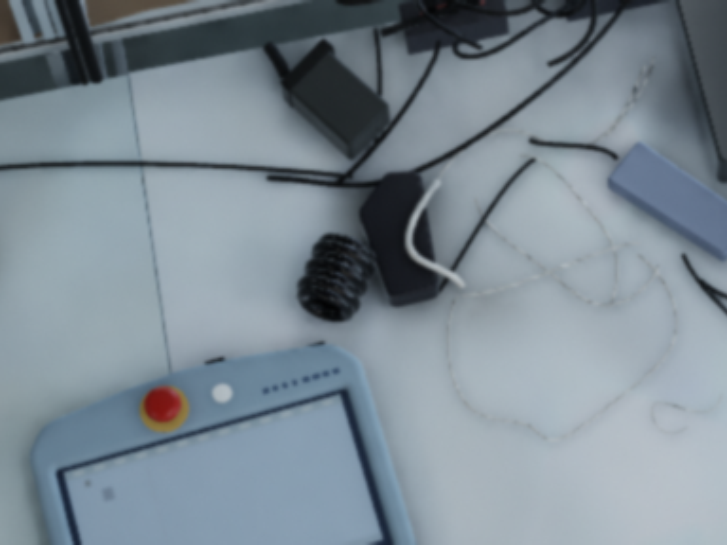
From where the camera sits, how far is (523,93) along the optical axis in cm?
269.5

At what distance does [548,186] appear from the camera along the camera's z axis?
265.1cm

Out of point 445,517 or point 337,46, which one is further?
point 337,46

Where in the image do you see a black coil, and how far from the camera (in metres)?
(337, 267), 2.565 metres

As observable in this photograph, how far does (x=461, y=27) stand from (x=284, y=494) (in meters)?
0.48

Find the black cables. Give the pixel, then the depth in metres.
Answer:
[548,16], 2.648 metres

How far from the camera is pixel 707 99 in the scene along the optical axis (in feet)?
8.62

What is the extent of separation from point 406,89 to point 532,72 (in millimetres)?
118

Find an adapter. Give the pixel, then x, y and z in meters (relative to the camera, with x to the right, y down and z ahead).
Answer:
(341, 95), at (-0.020, -0.161, 2.668)

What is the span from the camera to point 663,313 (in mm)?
2588

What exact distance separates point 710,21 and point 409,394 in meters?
0.44

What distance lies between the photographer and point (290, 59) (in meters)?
2.73

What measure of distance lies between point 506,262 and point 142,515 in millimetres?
399

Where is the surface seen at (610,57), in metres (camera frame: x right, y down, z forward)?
(0.228, -0.198, 2.704)

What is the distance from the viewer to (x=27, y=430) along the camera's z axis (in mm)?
2584

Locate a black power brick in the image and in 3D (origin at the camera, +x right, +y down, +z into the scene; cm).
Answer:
[385, 214], at (1.9, -5.2, 262.1)

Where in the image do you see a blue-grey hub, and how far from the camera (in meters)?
(720, 218), 2.606 meters

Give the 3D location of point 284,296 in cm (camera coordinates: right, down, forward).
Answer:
(-7.0, 2.1, 262.3)

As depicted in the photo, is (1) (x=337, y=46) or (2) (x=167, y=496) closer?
(2) (x=167, y=496)

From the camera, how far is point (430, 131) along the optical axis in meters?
2.69

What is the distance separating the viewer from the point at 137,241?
2.66 metres
